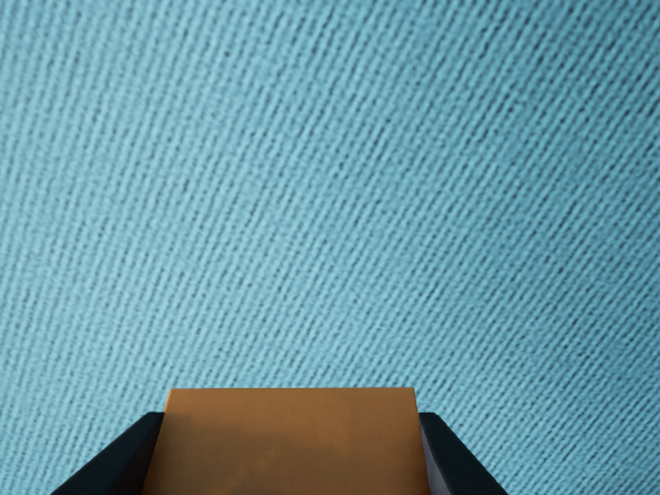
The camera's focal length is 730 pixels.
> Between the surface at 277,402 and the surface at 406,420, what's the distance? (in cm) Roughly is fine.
About 2 cm
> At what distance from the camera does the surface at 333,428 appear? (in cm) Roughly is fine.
About 11 cm
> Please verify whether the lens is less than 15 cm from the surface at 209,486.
Yes
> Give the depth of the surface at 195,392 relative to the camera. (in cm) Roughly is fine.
About 12 cm
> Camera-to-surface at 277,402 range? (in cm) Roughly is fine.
About 12 cm
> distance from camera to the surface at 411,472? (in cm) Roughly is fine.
About 10 cm
